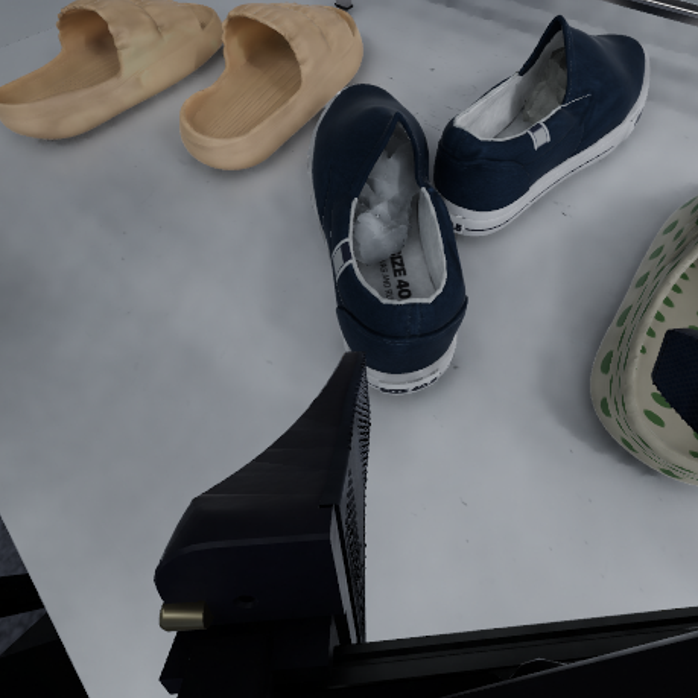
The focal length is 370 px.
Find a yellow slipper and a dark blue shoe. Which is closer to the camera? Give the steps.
Yellow slipper: pixel (114, 61), depth ≈ 38.2 cm
Dark blue shoe: pixel (412, 333), depth ≈ 16.3 cm
Compare the depths: 16.3 < 38.2
Closer to the camera: dark blue shoe
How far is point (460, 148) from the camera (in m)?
0.220
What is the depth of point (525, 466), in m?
0.198
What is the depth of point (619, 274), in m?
0.257
